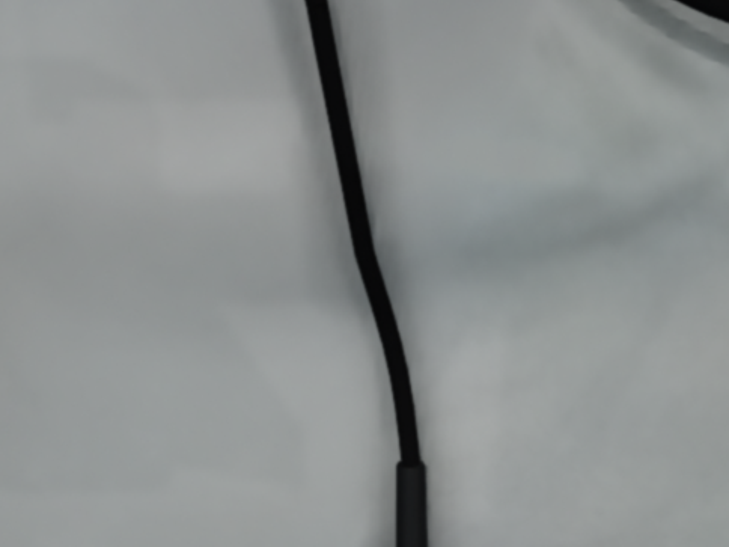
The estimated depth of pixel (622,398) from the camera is 6.0 inches.
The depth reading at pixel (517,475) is 6.1 inches.
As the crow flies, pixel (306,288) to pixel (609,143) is 2.0 inches.
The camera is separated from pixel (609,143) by 5.8 inches.
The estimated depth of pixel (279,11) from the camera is 5.7 inches.
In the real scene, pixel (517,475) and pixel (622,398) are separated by 0.8 inches, point to point.
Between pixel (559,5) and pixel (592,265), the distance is 1.5 inches.
